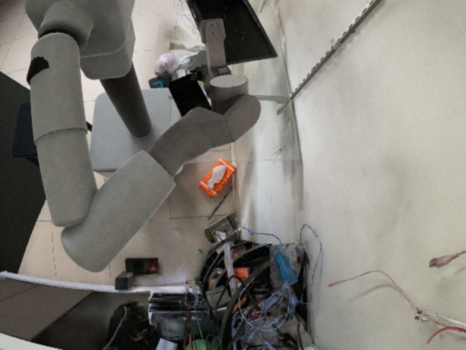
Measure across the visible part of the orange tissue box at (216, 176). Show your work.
True size ≈ 11.8 cm
Endpoints: (209, 171), (225, 183)
Apparent size = √((225 − 209)² + (183 − 171)²) = 20 px
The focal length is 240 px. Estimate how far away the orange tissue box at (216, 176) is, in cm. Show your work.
Distance from the camera = focal length × true size ÷ apparent size = 240 × 11.8 ÷ 20 = 141.6 cm
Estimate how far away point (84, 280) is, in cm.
121.5
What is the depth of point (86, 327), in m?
1.102
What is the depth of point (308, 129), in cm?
63.1
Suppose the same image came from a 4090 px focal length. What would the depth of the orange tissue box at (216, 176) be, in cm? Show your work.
Distance from the camera = focal length × true size ÷ apparent size = 4090 × 11.8 ÷ 20 = 2413.1 cm
